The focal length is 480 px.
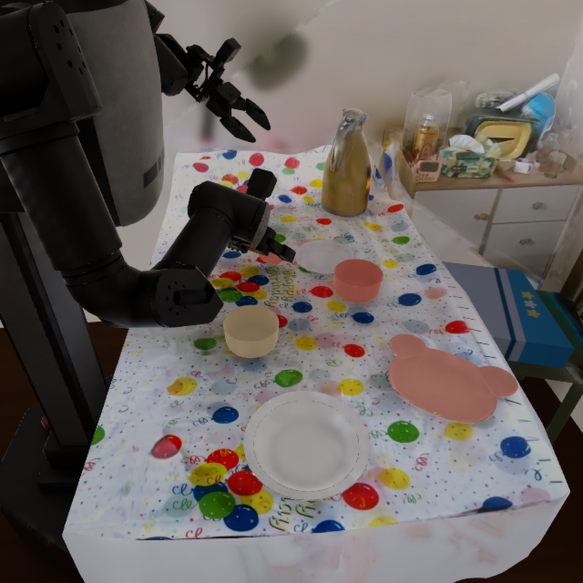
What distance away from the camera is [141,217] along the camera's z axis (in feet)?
2.617

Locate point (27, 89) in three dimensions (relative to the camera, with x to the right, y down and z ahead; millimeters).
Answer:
(-267, -204, 489)

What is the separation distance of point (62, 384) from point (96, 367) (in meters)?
0.131

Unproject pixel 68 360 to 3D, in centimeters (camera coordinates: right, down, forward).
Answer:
(-46.9, 14.5, 101.8)

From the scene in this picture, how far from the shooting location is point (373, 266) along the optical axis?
110.9cm

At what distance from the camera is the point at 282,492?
0.685m

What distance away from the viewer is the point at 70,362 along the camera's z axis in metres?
1.027

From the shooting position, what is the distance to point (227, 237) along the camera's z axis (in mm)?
787

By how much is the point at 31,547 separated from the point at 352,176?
4.407ft

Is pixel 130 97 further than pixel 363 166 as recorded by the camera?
No

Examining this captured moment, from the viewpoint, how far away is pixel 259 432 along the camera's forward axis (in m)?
0.774

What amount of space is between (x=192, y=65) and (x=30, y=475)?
3.622 feet

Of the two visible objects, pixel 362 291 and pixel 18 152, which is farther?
pixel 362 291

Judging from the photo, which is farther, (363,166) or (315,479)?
(363,166)

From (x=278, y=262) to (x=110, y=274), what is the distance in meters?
0.579

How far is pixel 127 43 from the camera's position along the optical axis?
2.075ft

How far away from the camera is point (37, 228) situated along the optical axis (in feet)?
1.787
